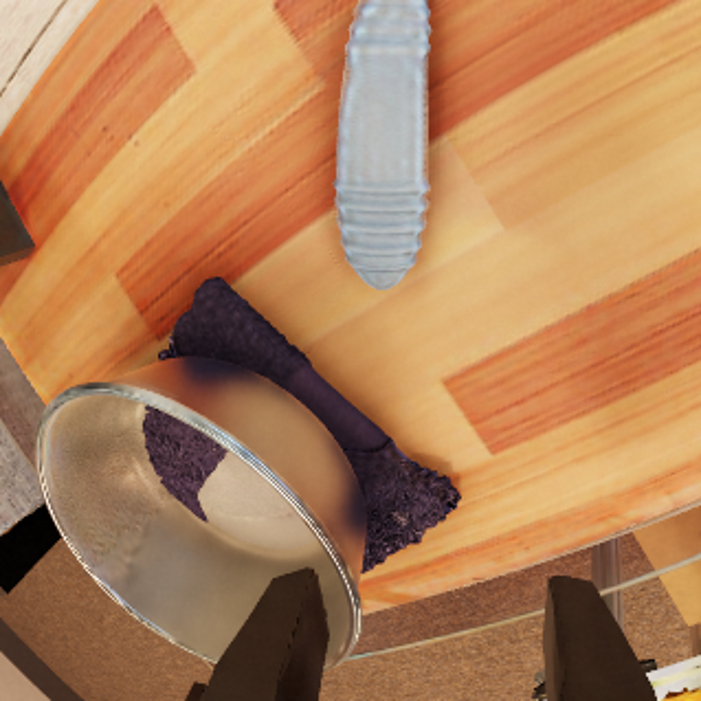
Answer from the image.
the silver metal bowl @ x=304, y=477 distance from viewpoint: 148 mm
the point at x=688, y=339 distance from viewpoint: 140 mm
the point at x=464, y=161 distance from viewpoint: 143 mm
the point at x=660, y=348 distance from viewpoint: 144 mm
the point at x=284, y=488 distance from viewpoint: 136 mm
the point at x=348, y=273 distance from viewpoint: 167 mm
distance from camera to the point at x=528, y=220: 143 mm
